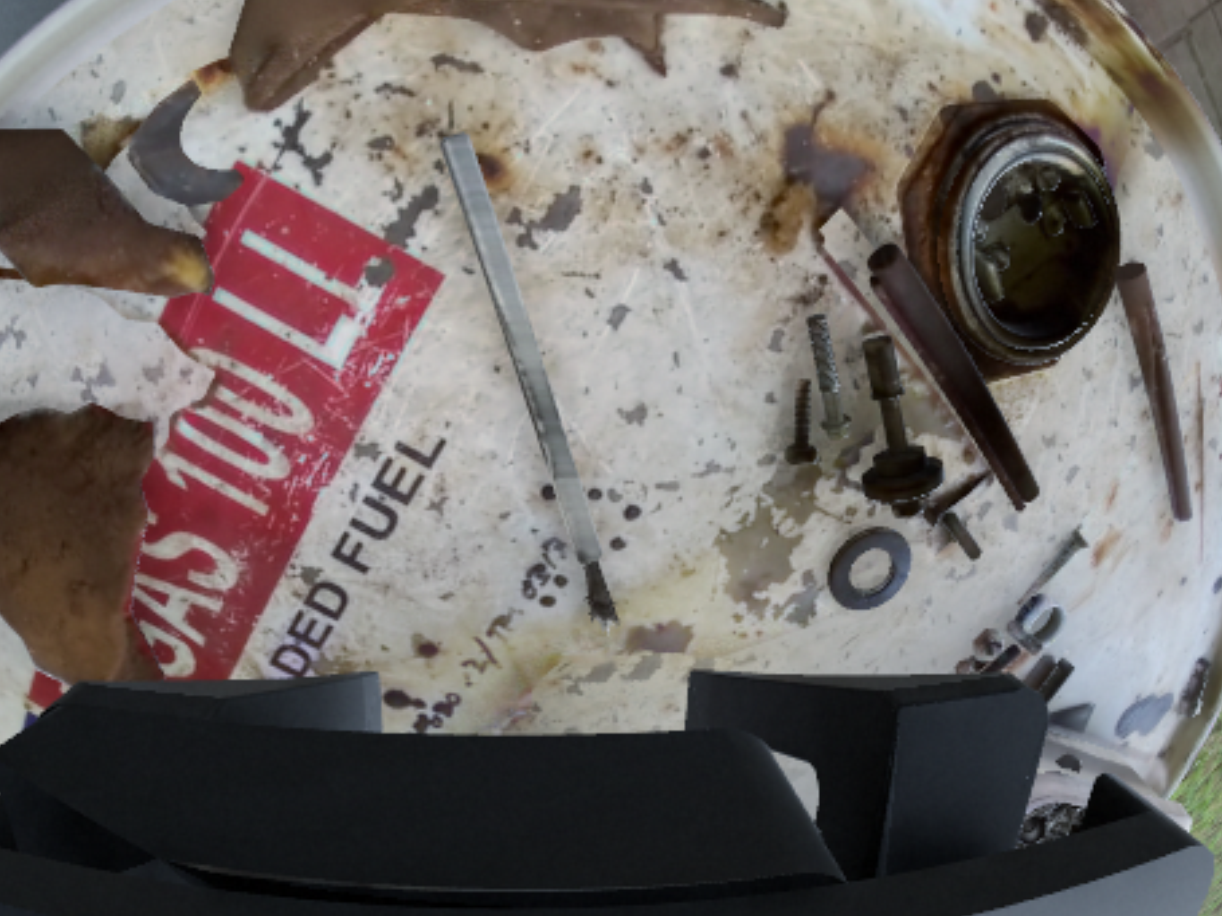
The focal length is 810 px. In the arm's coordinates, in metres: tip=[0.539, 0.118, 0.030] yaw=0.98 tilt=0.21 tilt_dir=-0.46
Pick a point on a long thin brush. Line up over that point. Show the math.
Long thin brush: pixel (573, 495)
Where the gripper would land: (518, 514)
Gap right in the image ≈ 0.015 m
Gap up in the image ≈ 0.009 m
Image right, in the arm's axes = (cos(yaw), sin(yaw)) = (cos(0.98), sin(0.98)) = (0.557, 0.830)
Image up, in the arm's axes = (-sin(yaw), cos(yaw)) = (-0.830, 0.557)
Move = gap right × image right + gap up × image up = 0.015 × (0.557, 0.830) + 0.009 × (-0.830, 0.557) = (0.001, 0.017) m
New position = tip + move = (0.539, 0.118) + (0.001, 0.017) = (0.540, 0.135) m
Length of the move = √(0.001² + 0.017²) = 0.017 m
Lined up before the move (within 0.02 m)? 0.017 < 0.02, so yes
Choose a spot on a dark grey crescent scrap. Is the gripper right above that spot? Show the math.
Dark grey crescent scrap: pixel (173, 178)
Where the gripper would land: (518, 514)
Gap right in the image ≈ -0.090 m
Gap up in the image ≈ 0.095 m
Image right, in the arm's axes = (cos(yaw), sin(yaw)) = (cos(0.98), sin(0.98)) = (0.557, 0.830)
Image up, in the arm's axes = (-sin(yaw), cos(yaw)) = (-0.830, 0.557)
Move = gap right × image right + gap up × image up = -0.090 × (0.557, 0.830) + 0.095 × (-0.830, 0.557) = (-0.129, -0.022) m
New position = tip + move = (0.539, 0.118) + (-0.129, -0.022) = (0.410, 0.096) m
Length of the move = √((-0.129)² + (-0.022)²) = 0.131 m
Lined up (within 0.02 m)? 0.131 ≥ 0.02, so no
